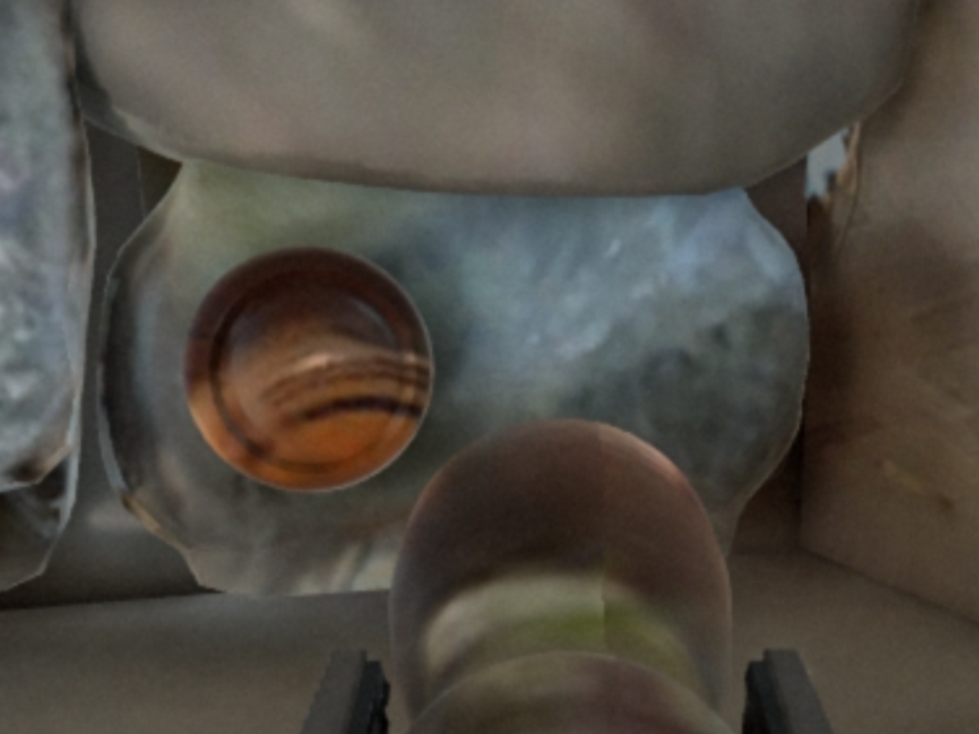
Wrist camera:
The round wooden box near (326, 329) — depth in m? Leave out the unit.
0.346
Would you say the round wooden box near (326, 329) is wider than 0.2 m? Write 1 for yes and 0 for no.
0
